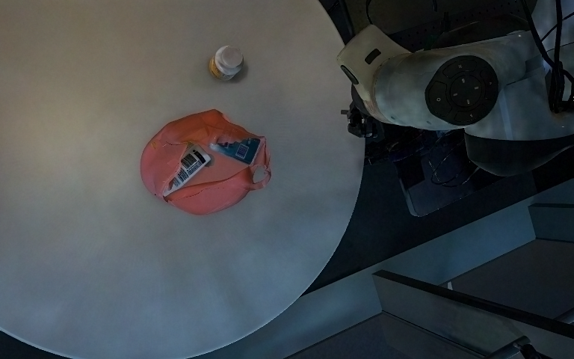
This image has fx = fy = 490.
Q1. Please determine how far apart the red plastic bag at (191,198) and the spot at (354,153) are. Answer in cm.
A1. around 38.2 cm

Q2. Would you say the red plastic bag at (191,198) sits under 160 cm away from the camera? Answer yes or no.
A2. yes

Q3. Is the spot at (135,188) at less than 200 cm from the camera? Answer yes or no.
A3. yes

